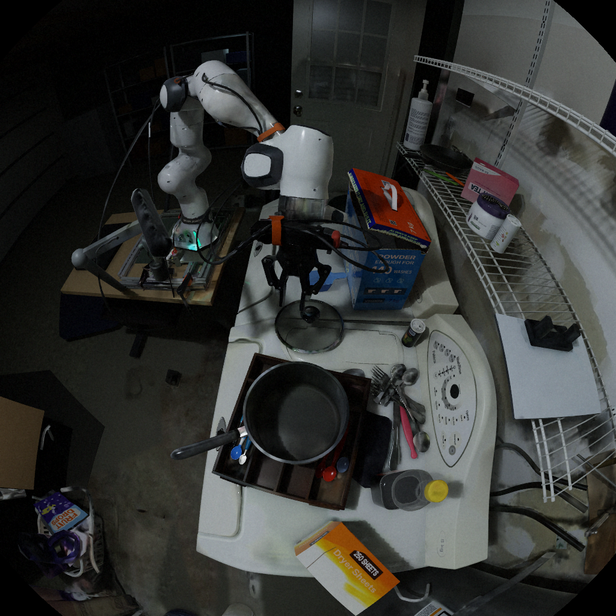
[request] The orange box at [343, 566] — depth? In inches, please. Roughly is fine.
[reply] About 13 inches
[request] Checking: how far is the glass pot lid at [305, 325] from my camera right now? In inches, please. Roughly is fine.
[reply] About 29 inches
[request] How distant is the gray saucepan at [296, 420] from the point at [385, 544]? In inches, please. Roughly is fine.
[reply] About 15 inches
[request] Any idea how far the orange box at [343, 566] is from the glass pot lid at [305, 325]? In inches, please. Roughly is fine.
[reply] About 23 inches
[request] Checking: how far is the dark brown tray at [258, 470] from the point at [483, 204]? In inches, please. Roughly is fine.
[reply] About 31 inches
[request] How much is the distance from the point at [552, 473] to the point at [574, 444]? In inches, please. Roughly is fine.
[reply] About 5 inches
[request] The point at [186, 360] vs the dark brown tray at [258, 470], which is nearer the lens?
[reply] The dark brown tray at [258, 470]
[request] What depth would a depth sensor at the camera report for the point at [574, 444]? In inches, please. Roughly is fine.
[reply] About 16 inches
